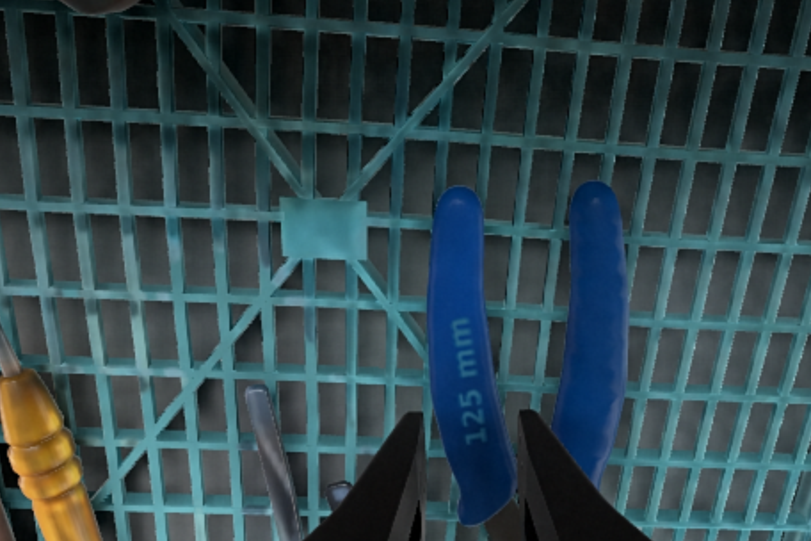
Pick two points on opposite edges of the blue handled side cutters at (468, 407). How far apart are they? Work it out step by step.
Actual span ≈ 1.5 cm
Opposite edges: (434, 412), (501, 403)
Span in pixels = √((501 - 434)² + (412 - 403)²) = 68 px
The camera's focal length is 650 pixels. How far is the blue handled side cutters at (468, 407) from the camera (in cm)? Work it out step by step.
Depth = focal length · actual span / span in pixels = 650 · 1.5 / 68 = 14.3 cm
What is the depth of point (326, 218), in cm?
13.3
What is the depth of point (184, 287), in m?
0.137
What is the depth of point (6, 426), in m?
0.133
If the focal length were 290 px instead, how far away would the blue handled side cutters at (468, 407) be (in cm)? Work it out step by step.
Depth = focal length · actual span / span in pixels = 290 · 1.5 / 68 = 6.4 cm
